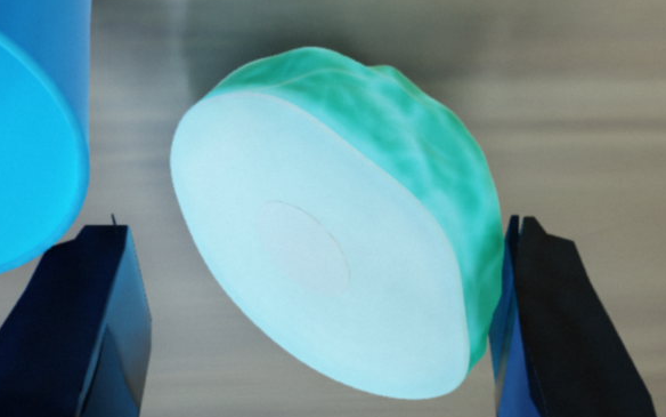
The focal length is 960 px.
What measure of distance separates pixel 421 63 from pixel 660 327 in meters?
0.098

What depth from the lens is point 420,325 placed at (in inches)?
5.40

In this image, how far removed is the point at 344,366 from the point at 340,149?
48 millimetres

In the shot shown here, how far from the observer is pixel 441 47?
0.526ft

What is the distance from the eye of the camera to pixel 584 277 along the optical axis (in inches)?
4.96

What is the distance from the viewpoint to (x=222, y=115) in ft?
0.448

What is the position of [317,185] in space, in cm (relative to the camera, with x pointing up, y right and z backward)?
(0.3, -0.2, -13.2)

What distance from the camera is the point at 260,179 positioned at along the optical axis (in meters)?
0.140

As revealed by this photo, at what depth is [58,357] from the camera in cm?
11.9

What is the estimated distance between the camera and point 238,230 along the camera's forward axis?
154 mm

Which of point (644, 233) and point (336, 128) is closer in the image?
point (336, 128)

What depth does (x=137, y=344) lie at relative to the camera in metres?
0.141

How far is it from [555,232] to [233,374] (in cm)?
8.2

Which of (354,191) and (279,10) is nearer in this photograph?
(354,191)

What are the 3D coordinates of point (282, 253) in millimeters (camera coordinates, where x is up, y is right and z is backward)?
(-7, -8, -149)

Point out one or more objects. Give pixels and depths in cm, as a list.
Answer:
- halved toy vegetable (294, 231): 14.3 cm

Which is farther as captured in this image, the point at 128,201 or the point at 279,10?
the point at 128,201

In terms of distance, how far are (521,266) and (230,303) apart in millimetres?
93
